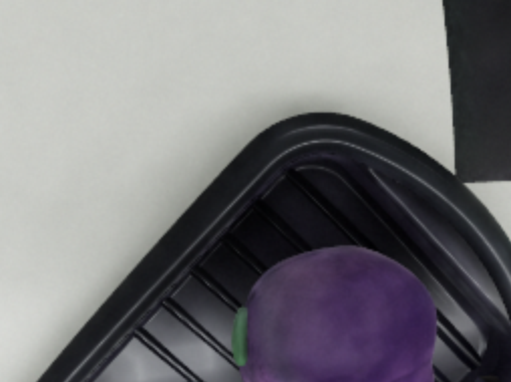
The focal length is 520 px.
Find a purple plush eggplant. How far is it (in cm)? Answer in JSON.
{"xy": [375, 320], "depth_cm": 14.8}
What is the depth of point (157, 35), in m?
0.18
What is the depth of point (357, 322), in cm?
14.6
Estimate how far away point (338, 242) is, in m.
0.20
